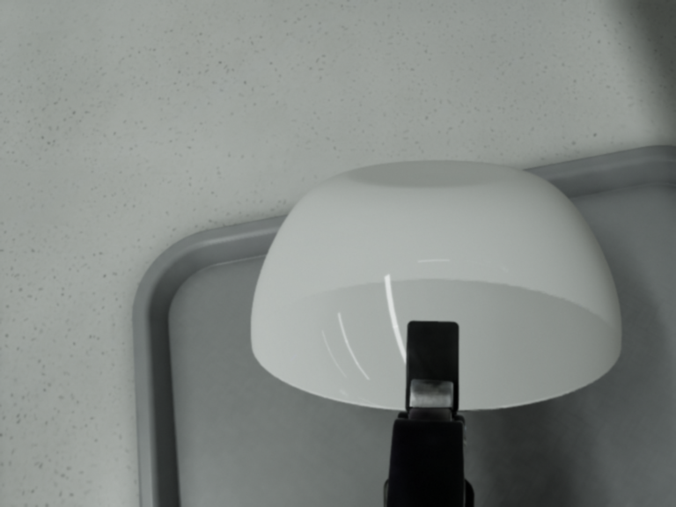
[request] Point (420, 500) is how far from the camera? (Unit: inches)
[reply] about 11.0 inches
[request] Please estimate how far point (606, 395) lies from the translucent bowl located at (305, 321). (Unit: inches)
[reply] about 8.8 inches
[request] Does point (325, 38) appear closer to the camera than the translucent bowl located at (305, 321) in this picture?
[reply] no
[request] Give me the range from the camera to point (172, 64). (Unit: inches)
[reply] about 25.6 inches
